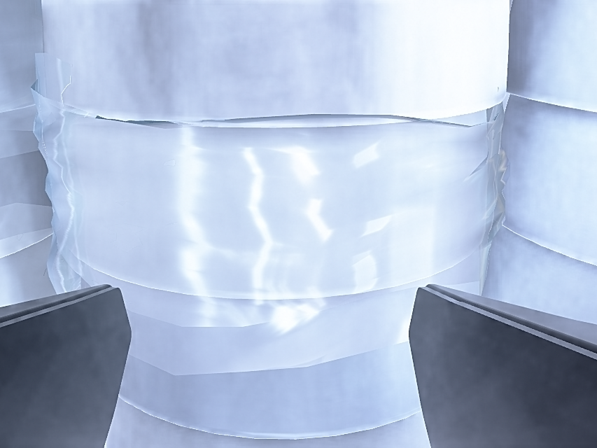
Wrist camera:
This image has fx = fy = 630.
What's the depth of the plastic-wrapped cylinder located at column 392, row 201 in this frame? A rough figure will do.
~12 cm
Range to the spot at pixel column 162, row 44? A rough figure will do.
~11 cm
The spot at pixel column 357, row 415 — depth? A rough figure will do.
~14 cm
